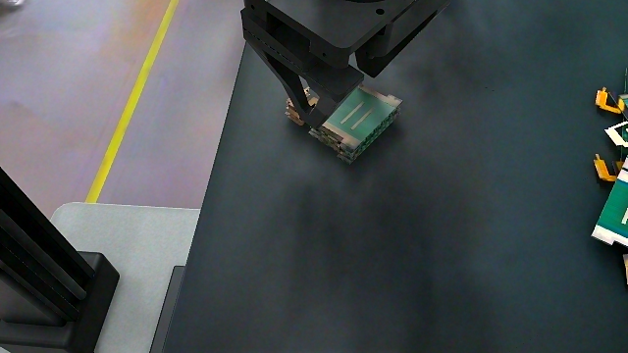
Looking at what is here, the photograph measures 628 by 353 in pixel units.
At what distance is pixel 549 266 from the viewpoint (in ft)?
0.93

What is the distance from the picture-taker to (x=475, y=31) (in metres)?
0.40

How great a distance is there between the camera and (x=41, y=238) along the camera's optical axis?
0.70 meters

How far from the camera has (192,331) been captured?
0.896ft

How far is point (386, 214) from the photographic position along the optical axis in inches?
12.19

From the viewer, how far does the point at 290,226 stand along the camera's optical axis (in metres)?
0.31

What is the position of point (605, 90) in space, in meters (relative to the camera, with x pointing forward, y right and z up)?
(0.359, 0.205, 0.060)

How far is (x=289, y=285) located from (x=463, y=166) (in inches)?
5.33

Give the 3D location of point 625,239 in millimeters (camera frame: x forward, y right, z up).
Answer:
(274, 167, -34)

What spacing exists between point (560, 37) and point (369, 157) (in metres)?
0.19

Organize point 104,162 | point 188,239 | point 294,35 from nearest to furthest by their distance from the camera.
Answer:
point 294,35
point 188,239
point 104,162

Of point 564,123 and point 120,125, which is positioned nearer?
point 564,123

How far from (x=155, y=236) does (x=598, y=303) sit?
810mm

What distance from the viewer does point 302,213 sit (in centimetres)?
31.3

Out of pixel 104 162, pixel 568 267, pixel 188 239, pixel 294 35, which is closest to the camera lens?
pixel 294 35

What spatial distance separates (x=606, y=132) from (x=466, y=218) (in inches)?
4.42

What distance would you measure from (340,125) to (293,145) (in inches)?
1.44

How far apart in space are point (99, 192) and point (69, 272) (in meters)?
0.54

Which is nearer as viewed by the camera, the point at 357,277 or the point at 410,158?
the point at 357,277

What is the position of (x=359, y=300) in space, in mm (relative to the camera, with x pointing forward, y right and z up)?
(278, 25, -68)

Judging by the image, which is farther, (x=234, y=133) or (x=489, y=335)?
(x=234, y=133)

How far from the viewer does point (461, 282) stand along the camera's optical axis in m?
0.28

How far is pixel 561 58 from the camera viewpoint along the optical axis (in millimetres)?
381
